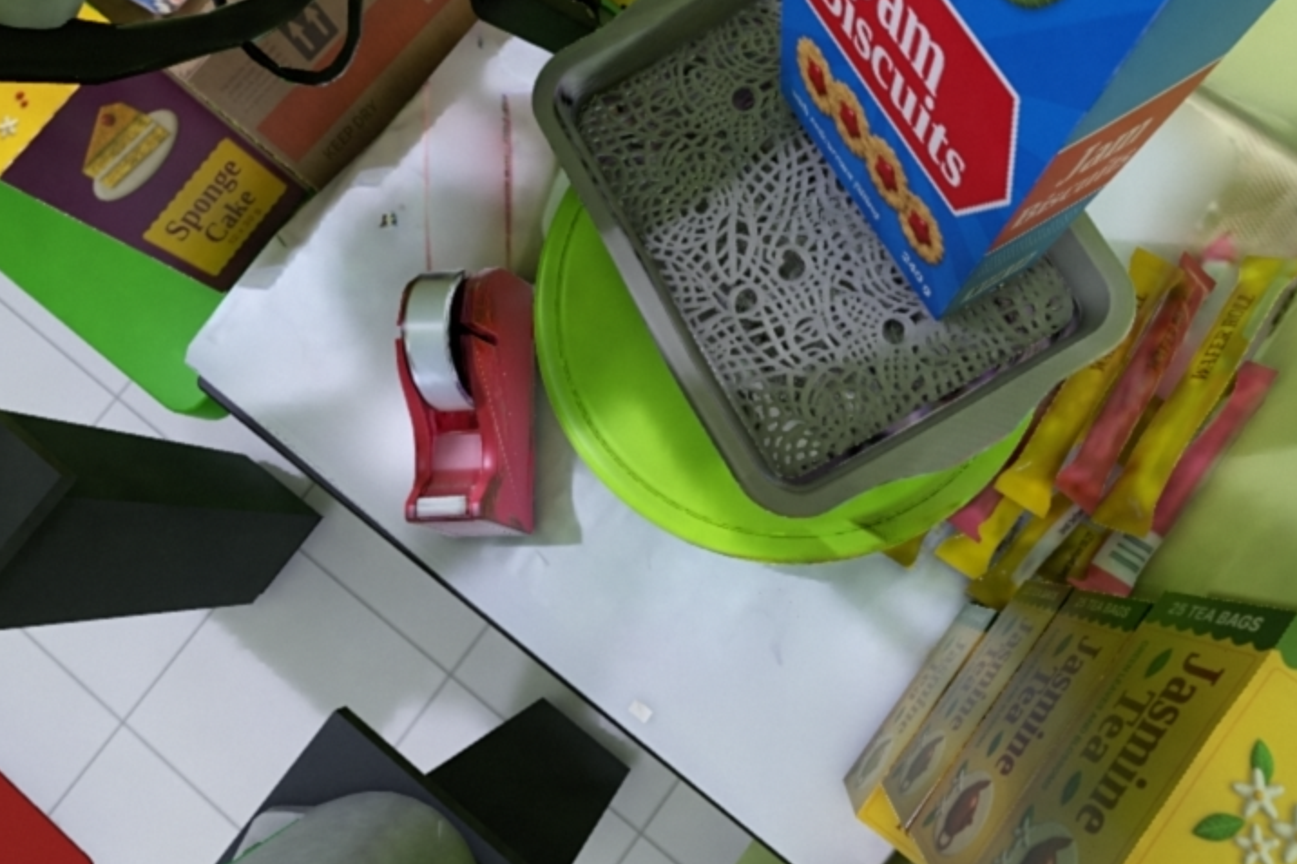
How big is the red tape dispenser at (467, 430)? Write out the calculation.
Physical size ≈ 16.4 cm
Endpoints: (463, 270), (470, 535)
Size in pixels = √((470 − 463)² + (535 − 270)²) = 265 px
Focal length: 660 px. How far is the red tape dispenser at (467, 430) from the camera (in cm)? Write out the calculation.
Distance from the camera = focal length × physical size / size in pixels = 660 × 16.4 / 265 = 40.8 cm
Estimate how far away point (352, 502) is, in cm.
46.9
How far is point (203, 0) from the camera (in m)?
0.403
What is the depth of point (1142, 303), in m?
0.417
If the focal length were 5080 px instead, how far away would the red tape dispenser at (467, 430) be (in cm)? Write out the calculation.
Distance from the camera = focal length × physical size / size in pixels = 5080 × 16.4 / 265 = 314.4 cm
